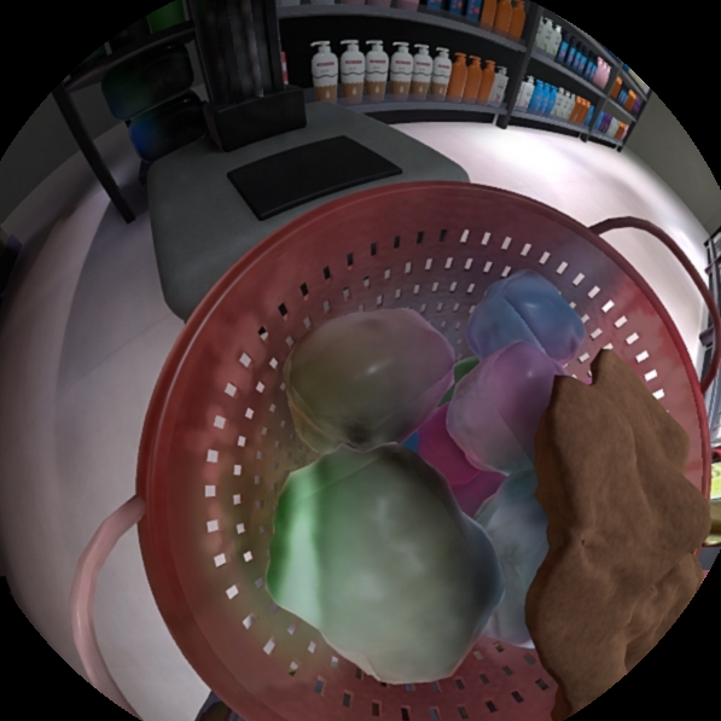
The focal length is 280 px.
**Find which of the brown cloth located at (603, 476) and the spot at (265, 92) lies farther from the camera. Answer in a sentence.**
Comparing how far the brown cloth located at (603, 476) and the spot at (265, 92) are from the camera, the farther is the spot at (265, 92).

**Which is at a greater distance from the camera, the spot at (273, 162) or the spot at (178, 597)? Answer in a sentence.**
Seen from the camera, of the spot at (273, 162) and the spot at (178, 597) the further one is the spot at (273, 162).

**What's the camera's distance to the spot at (167, 551)? A rough figure will do. Answer in a sentence.**
The distance between the lens and the spot at (167, 551) is 7 centimeters.

**Quick one: depth of the spot at (403, 309)? A rough figure will do. Tell me briefly.**
The depth of the spot at (403, 309) is 18 centimeters.

**Find the real distance, not the image one, between the spot at (320, 628) and the brown cloth located at (603, 476). A rough figure will do. Answer in a sentence.**
The actual distance between the spot at (320, 628) and the brown cloth located at (603, 476) is close to 11 centimeters.

**i need the depth for the spot at (332, 469)
A rough figure will do. Answer in a sentence.**
The camera sees the spot at (332, 469) at a depth of 10 centimeters.

